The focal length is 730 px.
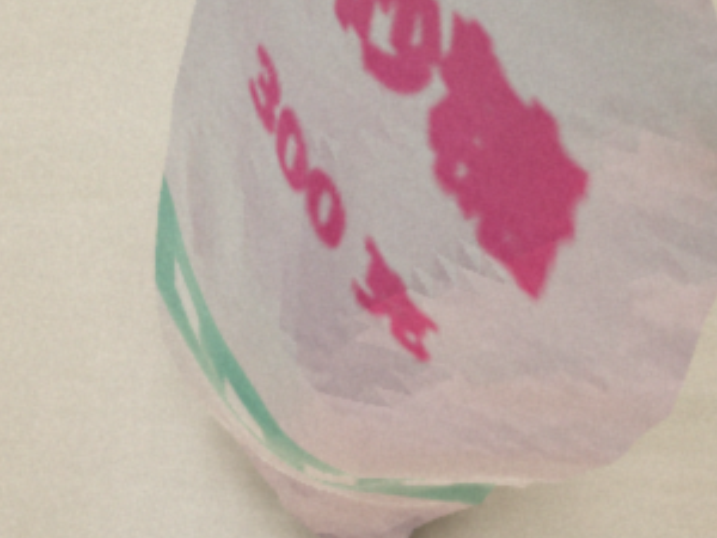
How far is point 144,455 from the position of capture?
187 millimetres

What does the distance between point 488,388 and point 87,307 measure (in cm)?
14.4

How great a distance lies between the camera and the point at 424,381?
0.10 metres

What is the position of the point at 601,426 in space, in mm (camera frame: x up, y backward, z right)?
(-16, -88, 24)

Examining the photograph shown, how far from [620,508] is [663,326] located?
0.12 metres

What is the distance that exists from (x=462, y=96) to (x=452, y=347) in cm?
2.9

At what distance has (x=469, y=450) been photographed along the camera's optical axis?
0.330ft

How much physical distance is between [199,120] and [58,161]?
0.390 ft

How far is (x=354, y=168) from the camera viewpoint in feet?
0.31

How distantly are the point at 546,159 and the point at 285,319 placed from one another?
4.3 centimetres

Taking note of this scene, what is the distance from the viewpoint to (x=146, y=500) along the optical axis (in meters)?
0.18

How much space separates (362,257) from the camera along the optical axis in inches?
3.74

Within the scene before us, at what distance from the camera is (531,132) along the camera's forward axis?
75 mm

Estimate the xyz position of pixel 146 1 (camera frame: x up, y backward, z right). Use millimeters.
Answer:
(97, -245, -76)

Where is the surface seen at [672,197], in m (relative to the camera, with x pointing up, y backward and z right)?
(0.007, -0.070, 0.026)

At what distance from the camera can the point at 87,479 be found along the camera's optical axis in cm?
18.4

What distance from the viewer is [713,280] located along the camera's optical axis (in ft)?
0.23
